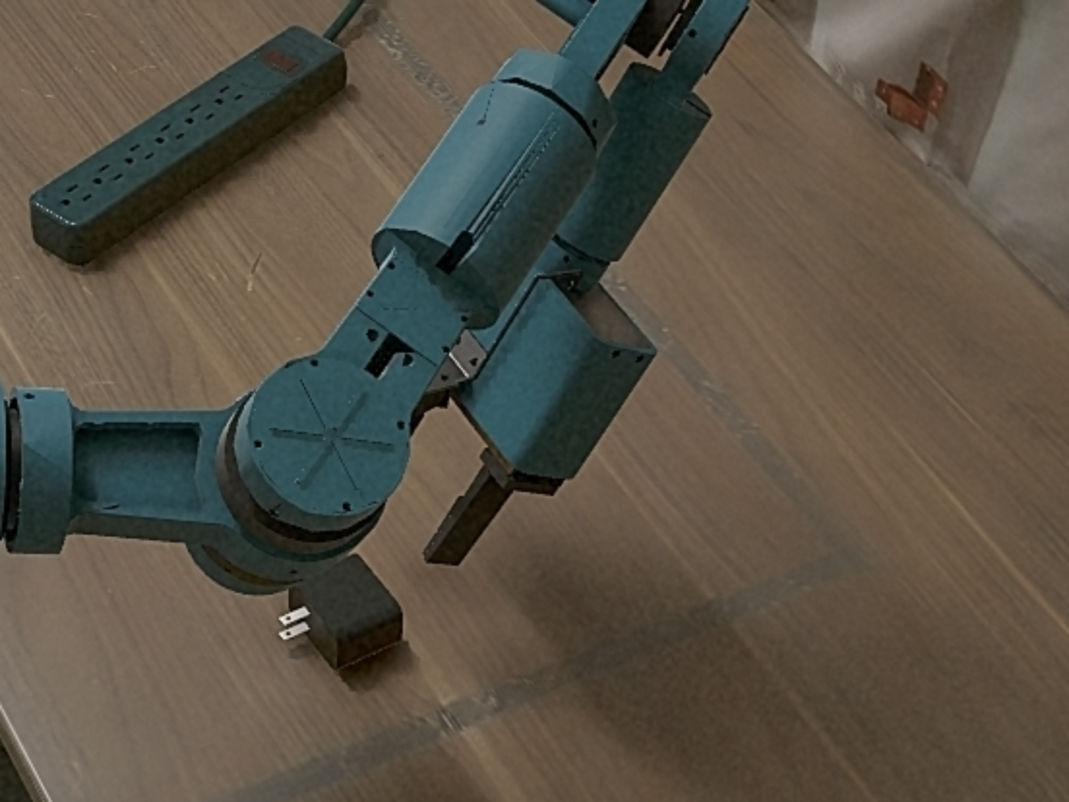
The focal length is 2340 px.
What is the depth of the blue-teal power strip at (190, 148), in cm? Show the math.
Physical size ≈ 5.5 cm
Edges: (164, 108), (210, 178)
Size in the image = √((210 − 164)² + (178 − 108)²) = 84 px
Depth = focal length × physical size / size in the image = 2340 × 5.5 / 84 = 153.2 cm
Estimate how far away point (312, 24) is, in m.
1.666
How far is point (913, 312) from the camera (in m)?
1.508
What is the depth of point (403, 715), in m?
1.260
